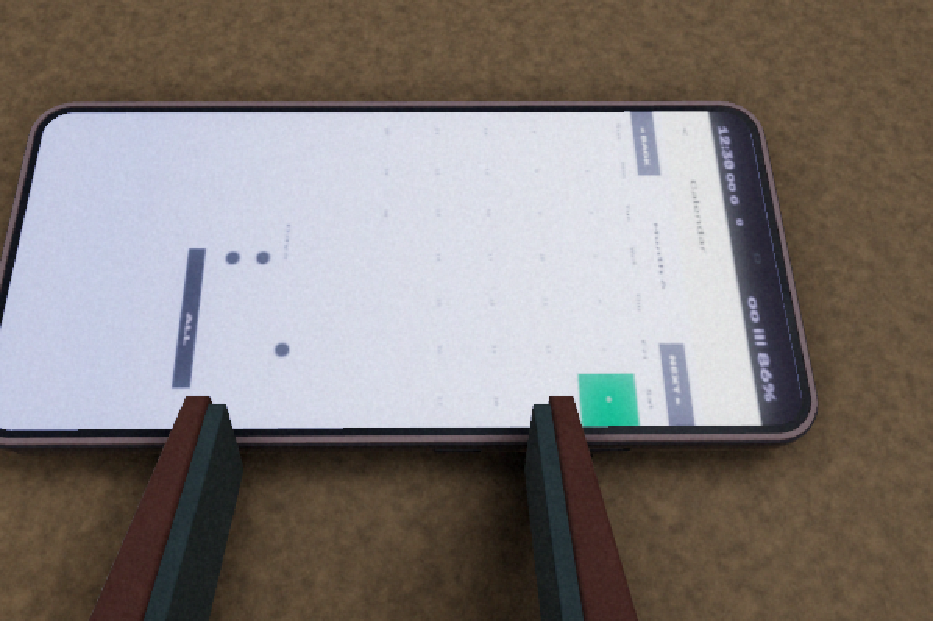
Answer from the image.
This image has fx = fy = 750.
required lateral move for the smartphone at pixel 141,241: left
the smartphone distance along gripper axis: 4 centimeters
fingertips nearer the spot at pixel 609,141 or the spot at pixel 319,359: the spot at pixel 319,359
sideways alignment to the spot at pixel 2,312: left: 8 centimeters
